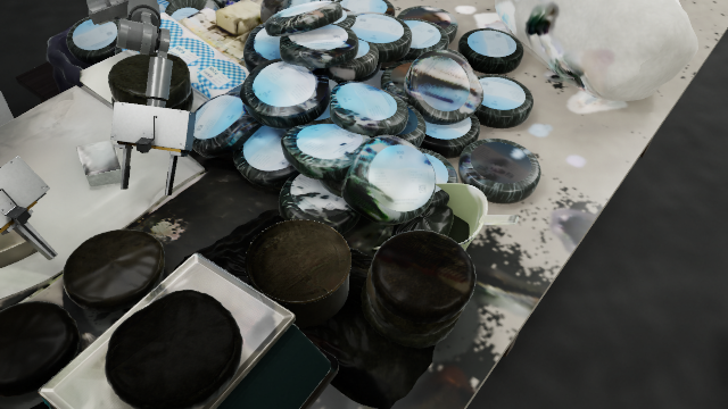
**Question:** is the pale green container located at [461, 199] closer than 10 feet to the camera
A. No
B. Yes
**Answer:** B

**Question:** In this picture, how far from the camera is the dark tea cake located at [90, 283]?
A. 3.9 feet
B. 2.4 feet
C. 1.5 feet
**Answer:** A

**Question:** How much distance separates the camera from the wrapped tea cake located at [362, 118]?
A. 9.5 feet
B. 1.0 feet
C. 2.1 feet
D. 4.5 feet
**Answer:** D

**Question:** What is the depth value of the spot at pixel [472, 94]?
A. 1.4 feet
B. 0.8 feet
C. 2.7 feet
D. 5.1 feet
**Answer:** D

